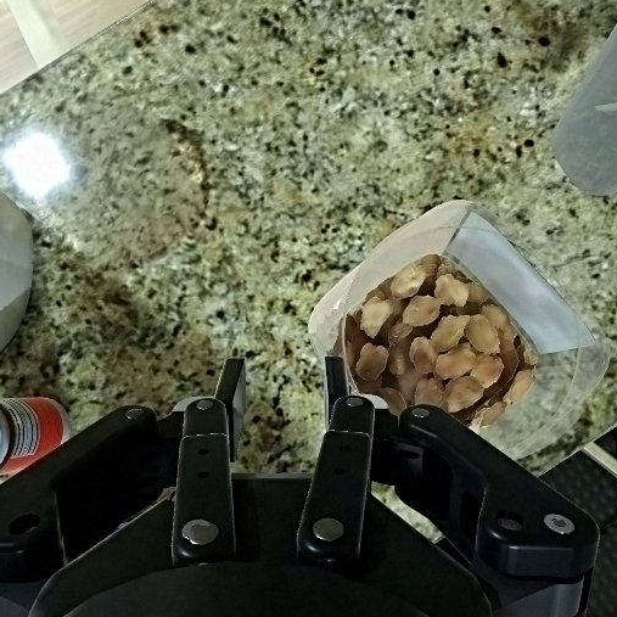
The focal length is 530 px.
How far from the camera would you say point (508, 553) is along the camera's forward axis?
10.6 cm

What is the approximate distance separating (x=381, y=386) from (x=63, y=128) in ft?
1.128

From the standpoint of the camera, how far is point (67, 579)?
9.9 centimetres

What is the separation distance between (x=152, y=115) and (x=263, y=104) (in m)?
0.095

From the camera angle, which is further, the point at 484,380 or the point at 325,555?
the point at 484,380

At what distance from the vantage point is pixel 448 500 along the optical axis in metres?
0.151

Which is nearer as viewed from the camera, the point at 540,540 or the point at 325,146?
the point at 540,540

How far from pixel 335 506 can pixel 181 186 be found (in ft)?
1.197

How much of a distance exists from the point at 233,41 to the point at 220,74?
0.032 meters

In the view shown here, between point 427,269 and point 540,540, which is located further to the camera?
point 427,269

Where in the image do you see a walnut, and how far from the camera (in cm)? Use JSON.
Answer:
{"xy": [427, 310], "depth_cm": 33.4}

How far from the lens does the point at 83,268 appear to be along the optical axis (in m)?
0.426

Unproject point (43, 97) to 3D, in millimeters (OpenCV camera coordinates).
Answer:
(-232, -184, 453)

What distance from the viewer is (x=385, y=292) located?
0.358 m

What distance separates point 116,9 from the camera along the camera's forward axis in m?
0.567

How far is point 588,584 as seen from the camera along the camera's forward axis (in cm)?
11.3

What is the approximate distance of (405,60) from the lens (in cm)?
42.4

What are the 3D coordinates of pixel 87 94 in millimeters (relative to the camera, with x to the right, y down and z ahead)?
(-192, -186, 449)
